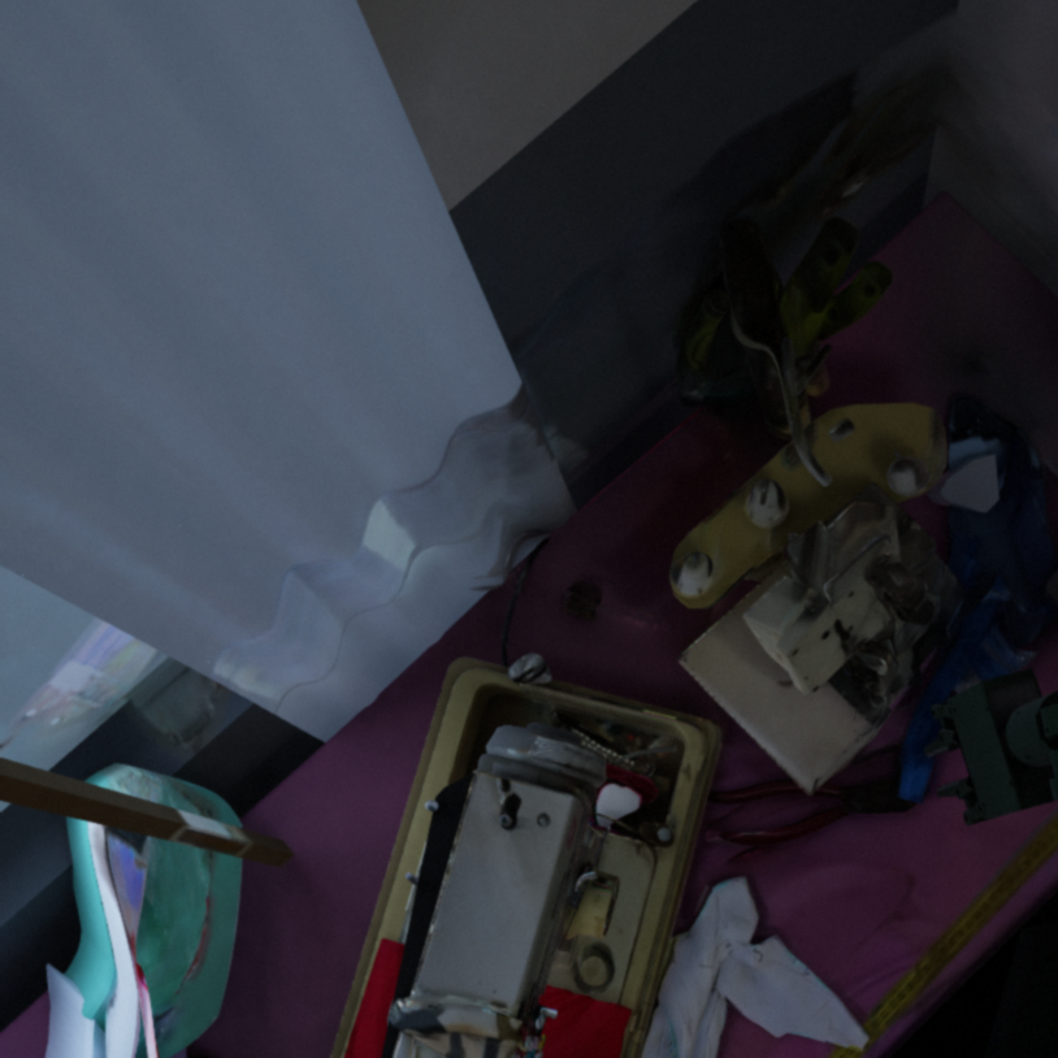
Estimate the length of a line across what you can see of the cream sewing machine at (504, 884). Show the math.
True span ≈ 23.9 cm
Edges: (391, 854), (673, 929)
Apparent span = sqrt((673 - 391)^2 + (929 - 854)^2) = 292 px
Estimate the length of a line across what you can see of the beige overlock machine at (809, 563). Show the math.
True span ≈ 23.3 cm
Edges: (698, 525), (957, 613)
Apparent span = sqrt((957 - 698)^2 + (613 - 525)^2) = 274 px
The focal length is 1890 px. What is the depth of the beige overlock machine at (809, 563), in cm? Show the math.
Distance = focal length * true span / apparent span = 1890 * 23.3 / 274 = 160.7 cm
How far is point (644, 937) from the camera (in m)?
1.511
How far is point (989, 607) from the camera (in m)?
1.603
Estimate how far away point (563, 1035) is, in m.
1.487
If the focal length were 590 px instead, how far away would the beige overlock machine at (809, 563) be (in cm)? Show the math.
Distance = focal length * true span / apparent span = 590 * 23.3 / 274 = 50.2 cm
